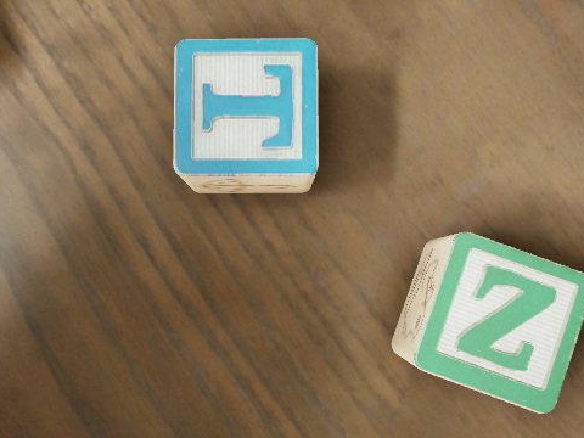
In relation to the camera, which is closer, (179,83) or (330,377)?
(179,83)

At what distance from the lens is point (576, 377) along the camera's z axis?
0.579 feet

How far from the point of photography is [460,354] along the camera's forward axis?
147 millimetres

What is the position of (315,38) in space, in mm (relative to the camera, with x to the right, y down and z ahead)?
(6, -46, 182)

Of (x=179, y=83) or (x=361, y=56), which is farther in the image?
(x=361, y=56)

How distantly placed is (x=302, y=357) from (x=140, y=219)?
0.174 ft

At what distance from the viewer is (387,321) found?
0.177 meters

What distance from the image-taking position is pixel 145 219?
17.8 cm

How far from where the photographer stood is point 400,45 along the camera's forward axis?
0.599 ft

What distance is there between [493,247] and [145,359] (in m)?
0.087

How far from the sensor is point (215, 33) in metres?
0.182

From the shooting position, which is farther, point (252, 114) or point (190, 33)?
point (190, 33)

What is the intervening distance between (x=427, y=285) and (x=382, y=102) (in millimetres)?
51

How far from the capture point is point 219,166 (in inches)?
5.84

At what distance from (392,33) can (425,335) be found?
8.0 centimetres

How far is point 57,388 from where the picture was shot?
0.570 ft

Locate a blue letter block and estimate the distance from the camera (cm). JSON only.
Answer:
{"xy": [225, 114], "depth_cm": 14.9}

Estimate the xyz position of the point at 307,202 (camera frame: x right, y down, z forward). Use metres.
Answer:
(0.004, -0.004, 0.179)
